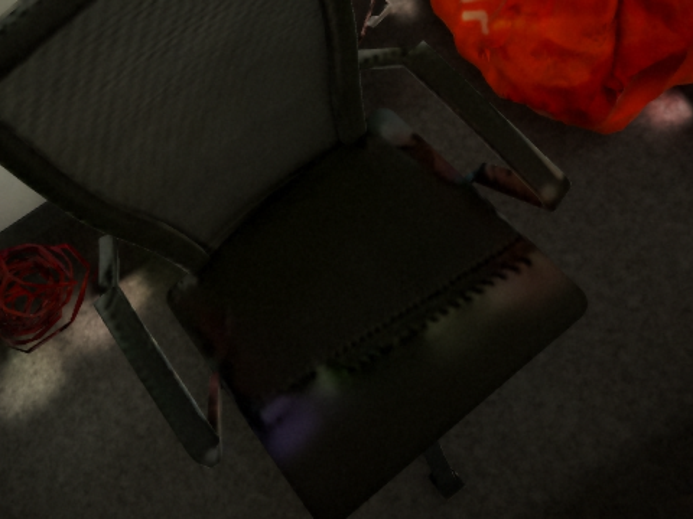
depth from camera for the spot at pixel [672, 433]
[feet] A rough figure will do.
~4 feet.
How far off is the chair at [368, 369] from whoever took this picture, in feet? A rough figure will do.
~3 feet.
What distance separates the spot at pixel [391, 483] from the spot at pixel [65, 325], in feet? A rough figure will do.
~3 feet.
